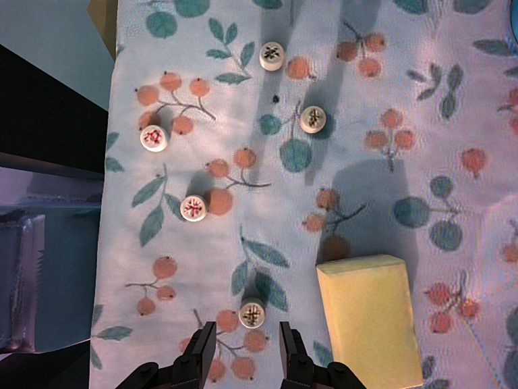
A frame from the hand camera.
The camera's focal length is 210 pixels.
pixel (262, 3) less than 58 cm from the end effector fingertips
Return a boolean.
True
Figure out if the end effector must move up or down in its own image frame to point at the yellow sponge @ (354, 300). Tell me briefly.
Looks like up.
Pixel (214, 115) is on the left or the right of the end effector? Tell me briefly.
Looks like left.
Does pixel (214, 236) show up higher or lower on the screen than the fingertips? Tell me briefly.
Pixel (214, 236) is higher in the shot.
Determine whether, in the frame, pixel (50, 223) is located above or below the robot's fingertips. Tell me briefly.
Pixel (50, 223) appears above the robot's fingertips in the frame.
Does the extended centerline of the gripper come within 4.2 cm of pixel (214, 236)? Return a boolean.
False
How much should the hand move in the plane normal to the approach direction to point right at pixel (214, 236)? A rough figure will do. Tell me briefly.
You'd move 3 cm to the left and 7 cm up.
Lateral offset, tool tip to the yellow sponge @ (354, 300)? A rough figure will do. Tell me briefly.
From here, 9 cm to the right.
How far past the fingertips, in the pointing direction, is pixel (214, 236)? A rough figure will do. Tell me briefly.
About 4 cm, forward only.
